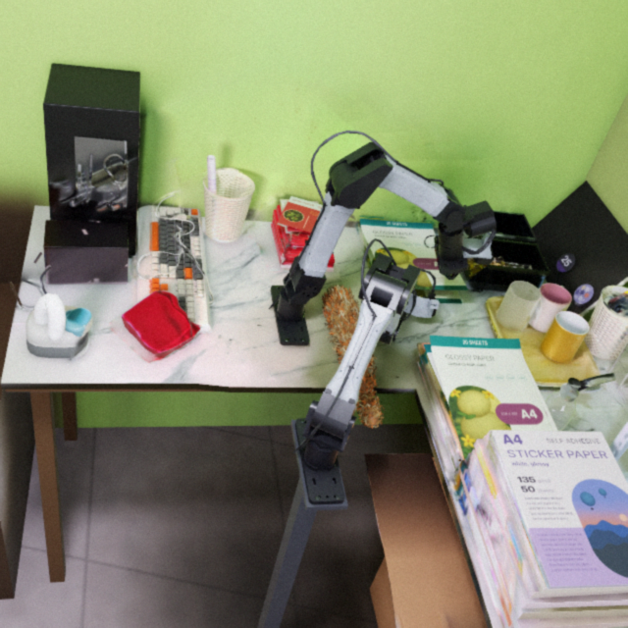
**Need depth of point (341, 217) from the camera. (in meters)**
1.56 m

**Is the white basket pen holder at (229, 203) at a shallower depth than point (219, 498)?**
yes

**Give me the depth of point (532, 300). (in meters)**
1.89 m

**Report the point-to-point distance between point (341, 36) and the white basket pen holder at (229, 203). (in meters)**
0.47 m

